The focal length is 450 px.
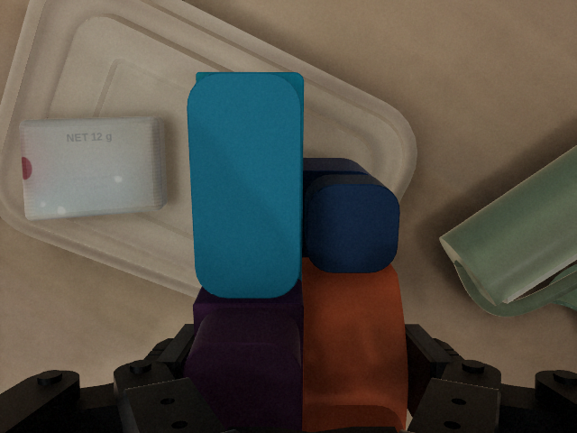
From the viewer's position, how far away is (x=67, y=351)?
0.930 feet

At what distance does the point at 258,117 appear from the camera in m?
0.11

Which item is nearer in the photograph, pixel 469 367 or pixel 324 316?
pixel 469 367

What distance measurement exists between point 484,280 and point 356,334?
0.11 meters

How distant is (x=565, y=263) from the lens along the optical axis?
228mm

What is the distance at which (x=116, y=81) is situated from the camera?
19.4 centimetres

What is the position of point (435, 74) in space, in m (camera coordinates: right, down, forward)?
(0.080, -0.078, 0.247)

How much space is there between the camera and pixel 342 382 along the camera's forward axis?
13.4cm

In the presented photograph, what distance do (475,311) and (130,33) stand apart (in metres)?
0.25

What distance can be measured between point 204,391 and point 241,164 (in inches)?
2.27

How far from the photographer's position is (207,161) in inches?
4.60

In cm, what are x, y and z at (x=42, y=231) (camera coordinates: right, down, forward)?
(-12.0, 0.7, 22.1)

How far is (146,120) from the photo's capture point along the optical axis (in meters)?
0.18

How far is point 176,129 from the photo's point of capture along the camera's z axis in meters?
0.20

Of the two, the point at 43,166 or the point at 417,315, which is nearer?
the point at 43,166

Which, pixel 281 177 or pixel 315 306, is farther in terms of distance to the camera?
pixel 315 306

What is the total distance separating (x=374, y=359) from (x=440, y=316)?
165mm
